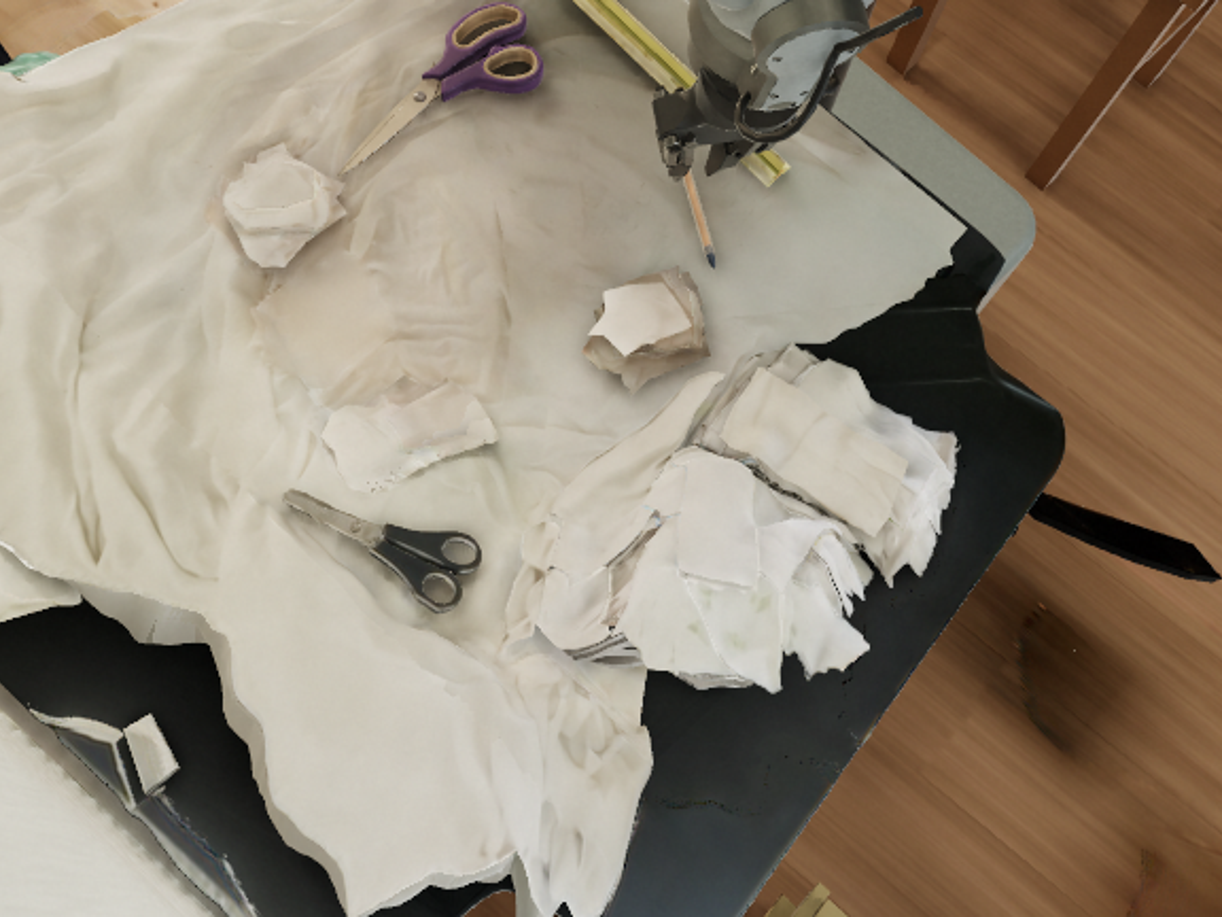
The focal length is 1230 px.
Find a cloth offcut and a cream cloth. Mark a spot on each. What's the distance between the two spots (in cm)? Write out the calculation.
Cloth offcut: pixel (709, 548), depth ≈ 74.9 cm
Cream cloth: pixel (802, 459), depth ≈ 81.9 cm
Offset across the image ≈ 8.6 cm
Depth offset = 81.9 − 74.9 = 7.0 cm
Distance = √(offset across the image² + depth offset²) = √(8.6² + 7.0²) = 11.1 cm
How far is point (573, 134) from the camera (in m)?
0.923
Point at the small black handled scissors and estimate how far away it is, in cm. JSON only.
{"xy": [425, 561], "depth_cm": 77.5}
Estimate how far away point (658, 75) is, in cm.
93.4
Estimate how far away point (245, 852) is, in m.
0.731
